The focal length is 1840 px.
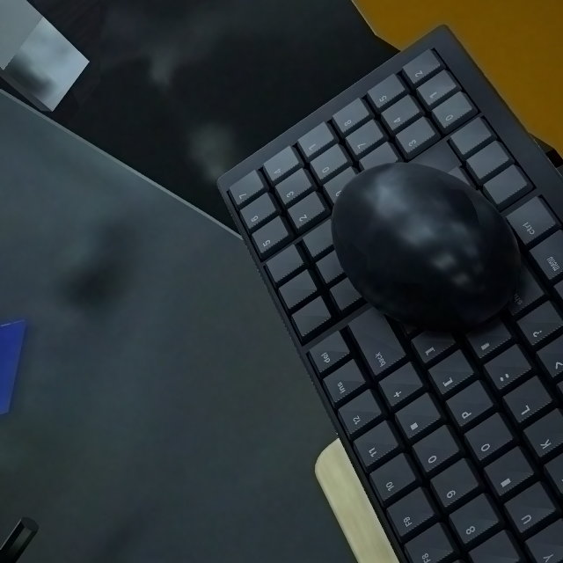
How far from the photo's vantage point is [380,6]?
7.643ft

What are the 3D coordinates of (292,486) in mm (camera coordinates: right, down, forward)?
(6, 117, 1049)

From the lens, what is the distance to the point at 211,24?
1.17 metres

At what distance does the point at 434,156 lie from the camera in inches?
30.63

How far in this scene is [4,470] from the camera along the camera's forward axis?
3.213 ft

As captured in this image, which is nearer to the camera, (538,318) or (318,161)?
(538,318)

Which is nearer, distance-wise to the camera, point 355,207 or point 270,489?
point 355,207

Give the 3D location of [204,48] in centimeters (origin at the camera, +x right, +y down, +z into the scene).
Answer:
(-4.8, -14.6, 115.5)

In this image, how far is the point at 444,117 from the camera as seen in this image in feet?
2.58

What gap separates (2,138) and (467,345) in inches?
10.92

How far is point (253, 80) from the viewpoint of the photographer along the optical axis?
1.10 meters

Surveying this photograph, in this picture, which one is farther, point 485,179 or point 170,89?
point 170,89

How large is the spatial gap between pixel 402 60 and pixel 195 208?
5.89 inches

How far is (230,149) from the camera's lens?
3.528ft

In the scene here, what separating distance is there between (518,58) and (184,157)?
108.0cm

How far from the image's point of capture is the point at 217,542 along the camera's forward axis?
3.466ft

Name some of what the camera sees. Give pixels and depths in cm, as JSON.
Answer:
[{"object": "mouse", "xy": [431, 226], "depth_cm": 69.5}]

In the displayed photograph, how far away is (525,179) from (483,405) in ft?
0.36
